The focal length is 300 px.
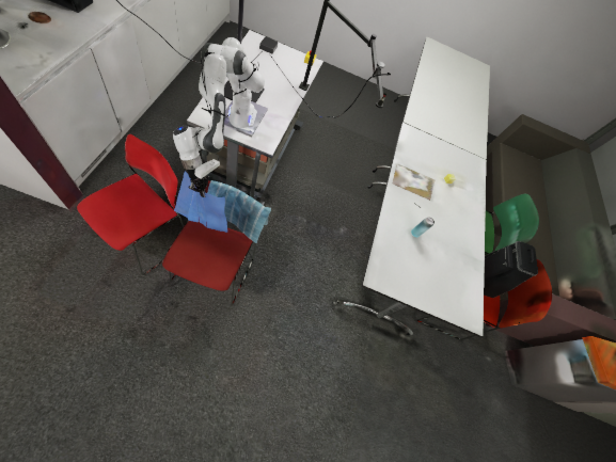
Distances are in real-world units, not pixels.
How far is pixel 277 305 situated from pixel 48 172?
176.1 centimetres

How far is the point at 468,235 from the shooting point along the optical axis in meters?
2.11

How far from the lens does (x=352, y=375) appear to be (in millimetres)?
2192

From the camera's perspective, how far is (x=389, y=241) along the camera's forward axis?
1.92 metres

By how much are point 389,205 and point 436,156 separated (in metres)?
0.71

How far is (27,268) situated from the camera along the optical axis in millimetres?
1978

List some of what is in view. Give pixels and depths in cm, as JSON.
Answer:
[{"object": "black case", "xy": [499, 268], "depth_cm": 203.5}, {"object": "light blue striped towel", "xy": [254, 216], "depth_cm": 179.5}, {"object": "dark red chair", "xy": [208, 257], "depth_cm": 187.0}, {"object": "blue cloth", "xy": [195, 207], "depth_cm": 166.2}, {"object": "bright red chair", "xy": [141, 214], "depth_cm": 190.5}]

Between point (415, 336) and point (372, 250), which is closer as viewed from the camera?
point (372, 250)

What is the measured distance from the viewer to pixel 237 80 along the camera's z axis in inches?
68.24

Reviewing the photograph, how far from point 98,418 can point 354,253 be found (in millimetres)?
2103

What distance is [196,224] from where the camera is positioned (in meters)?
1.98

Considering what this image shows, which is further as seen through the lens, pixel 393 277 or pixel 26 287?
pixel 26 287

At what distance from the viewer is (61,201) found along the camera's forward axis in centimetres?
213.2

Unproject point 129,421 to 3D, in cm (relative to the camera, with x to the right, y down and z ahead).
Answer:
(-105.4, 113.2, 174.2)

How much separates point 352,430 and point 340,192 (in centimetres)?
195.6

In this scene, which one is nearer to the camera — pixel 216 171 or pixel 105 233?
pixel 105 233

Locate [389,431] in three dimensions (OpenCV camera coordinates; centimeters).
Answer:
(55.8, 137.9, 207.8)

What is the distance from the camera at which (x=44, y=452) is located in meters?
1.59
